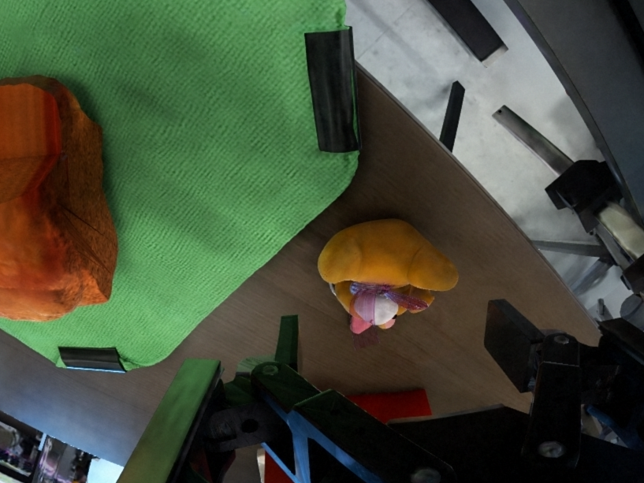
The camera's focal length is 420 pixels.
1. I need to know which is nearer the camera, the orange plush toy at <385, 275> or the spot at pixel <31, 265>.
The spot at pixel <31, 265> is closer to the camera.
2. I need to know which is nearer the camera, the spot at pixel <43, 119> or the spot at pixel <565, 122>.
The spot at pixel <43, 119> is closer to the camera.
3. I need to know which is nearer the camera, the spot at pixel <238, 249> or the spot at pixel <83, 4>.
The spot at pixel <83, 4> is closer to the camera.
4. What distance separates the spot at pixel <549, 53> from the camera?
5.8 inches or so.
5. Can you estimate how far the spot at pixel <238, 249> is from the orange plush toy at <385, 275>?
Around 2.8 inches, point to point.
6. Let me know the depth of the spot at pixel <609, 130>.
6.5 inches.
